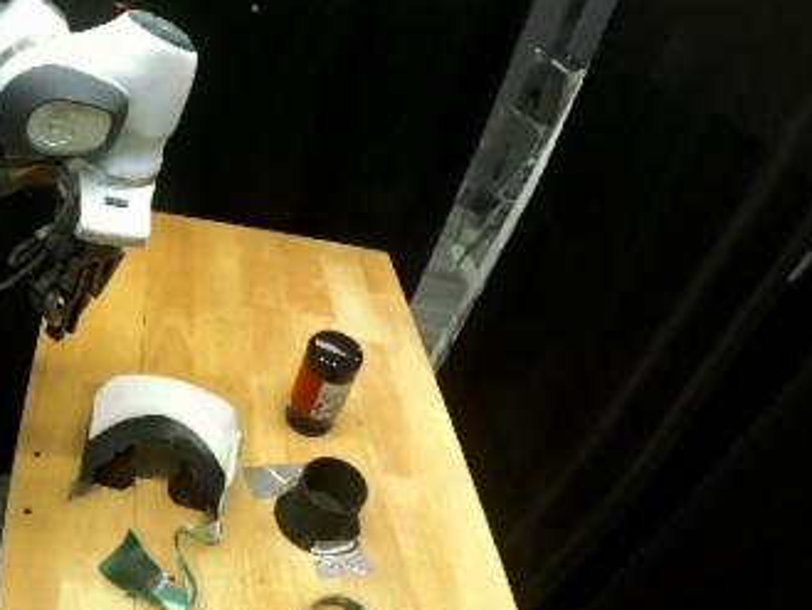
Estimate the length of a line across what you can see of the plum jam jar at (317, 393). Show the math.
Actual size ≈ 13.3 cm
Opposite edges: (304, 429), (342, 333)
Size in pixels = √((342 − 304)² + (429 − 333)²) = 103 px
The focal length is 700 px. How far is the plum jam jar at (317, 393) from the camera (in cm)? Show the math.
Distance from the camera = focal length × actual size / size in pixels = 700 × 13.3 / 103 = 90.4 cm
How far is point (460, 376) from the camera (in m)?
1.545
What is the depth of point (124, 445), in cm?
72.9
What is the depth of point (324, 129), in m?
1.195
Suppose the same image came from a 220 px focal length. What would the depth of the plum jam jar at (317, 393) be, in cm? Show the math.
Distance from the camera = focal length × actual size / size in pixels = 220 × 13.3 / 103 = 28.4 cm
